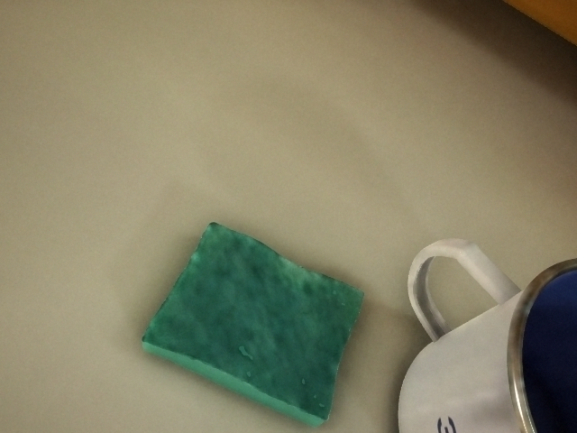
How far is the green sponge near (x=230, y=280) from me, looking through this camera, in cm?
Approximately 18.8 centimeters.
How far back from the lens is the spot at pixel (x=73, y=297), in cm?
Approximately 18.9 centimeters.
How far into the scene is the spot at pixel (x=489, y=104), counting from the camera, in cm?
Approximately 32.5 centimeters.
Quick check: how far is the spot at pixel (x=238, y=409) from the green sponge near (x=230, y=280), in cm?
Approximately 5.3 centimeters.
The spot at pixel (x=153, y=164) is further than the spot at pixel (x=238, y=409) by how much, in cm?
Approximately 4.8 centimeters.
